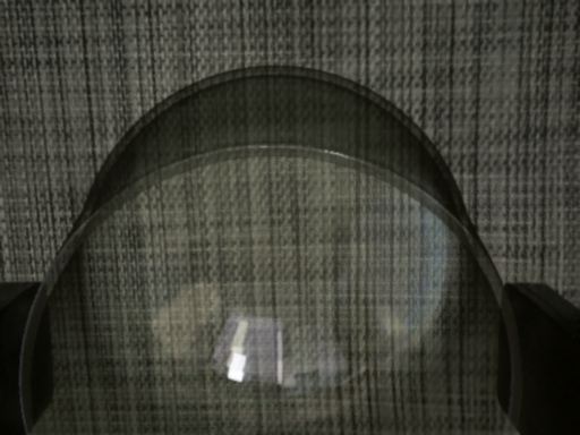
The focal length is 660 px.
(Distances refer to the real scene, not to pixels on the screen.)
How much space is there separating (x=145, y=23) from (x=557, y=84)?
0.132 metres

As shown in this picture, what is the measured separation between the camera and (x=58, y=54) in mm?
210

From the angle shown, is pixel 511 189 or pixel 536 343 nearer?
pixel 536 343

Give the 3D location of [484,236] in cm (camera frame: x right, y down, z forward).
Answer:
(6.4, 0.6, 21.7)

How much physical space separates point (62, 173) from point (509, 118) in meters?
0.147

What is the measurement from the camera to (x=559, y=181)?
8.41 inches

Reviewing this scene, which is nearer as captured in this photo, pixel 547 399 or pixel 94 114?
pixel 547 399

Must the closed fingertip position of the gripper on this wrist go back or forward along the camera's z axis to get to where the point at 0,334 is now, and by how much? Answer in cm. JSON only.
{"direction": "back", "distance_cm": 2.9}

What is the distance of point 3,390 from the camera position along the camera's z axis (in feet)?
0.310

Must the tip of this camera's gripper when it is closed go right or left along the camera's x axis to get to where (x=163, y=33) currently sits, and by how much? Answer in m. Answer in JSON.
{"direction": "left", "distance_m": 0.037}

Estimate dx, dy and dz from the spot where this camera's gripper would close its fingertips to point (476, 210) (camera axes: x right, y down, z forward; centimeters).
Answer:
(6.4, -2.1, 9.4)

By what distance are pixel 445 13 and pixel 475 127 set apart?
1.46 inches

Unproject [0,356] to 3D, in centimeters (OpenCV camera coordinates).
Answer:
(-4.1, 2.0, 9.3)

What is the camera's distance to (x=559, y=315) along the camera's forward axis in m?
0.092

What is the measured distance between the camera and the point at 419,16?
0.675ft

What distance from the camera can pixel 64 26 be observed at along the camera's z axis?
208 mm

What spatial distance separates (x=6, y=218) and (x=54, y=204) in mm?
18

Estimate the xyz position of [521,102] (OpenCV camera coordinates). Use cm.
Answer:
(7.4, -3.7, 21.0)

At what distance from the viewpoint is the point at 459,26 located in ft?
0.676

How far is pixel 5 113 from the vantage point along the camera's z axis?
0.214m

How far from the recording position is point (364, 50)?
20.8 cm

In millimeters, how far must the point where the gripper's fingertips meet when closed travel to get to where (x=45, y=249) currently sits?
130

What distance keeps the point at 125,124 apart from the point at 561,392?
6.47 inches

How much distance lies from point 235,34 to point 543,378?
15.0 cm
